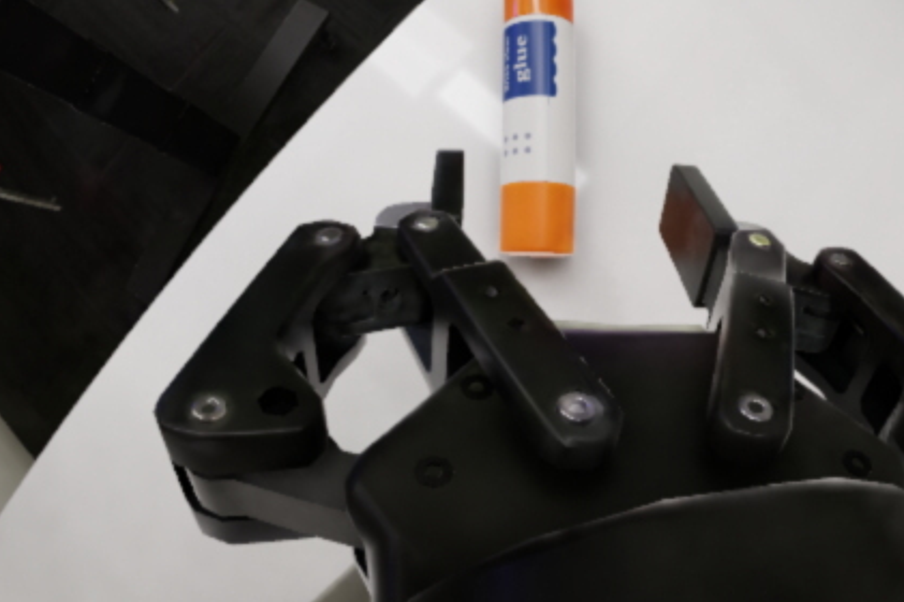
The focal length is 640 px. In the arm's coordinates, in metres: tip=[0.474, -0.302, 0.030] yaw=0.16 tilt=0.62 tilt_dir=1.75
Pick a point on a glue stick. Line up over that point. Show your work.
Glue stick: at (537, 140)
Going straight down, the gripper lands at: (544, 202)
Error right in the picture: about -0.004 m
Error up in the picture: about 0.022 m
Picture right, in the arm's axes = (cos(yaw), sin(yaw)) = (cos(0.16), sin(0.16)) = (0.987, 0.159)
Picture up, in the arm's axes = (-sin(yaw), cos(yaw)) = (-0.159, 0.987)
Move = error right * picture right + error up * picture up = -0.004 * (0.987, 0.159) + 0.022 * (-0.159, 0.987) = (-0.007, 0.021) m
New position = tip + move = (0.474, -0.302) + (-0.007, 0.021) = (0.467, -0.281) m
Distance to move = sqrt((-0.007)^2 + 0.021^2) = 0.022 m
Lined up to begin with (within 0.02 m)? 0.022 >= 0.02, so no
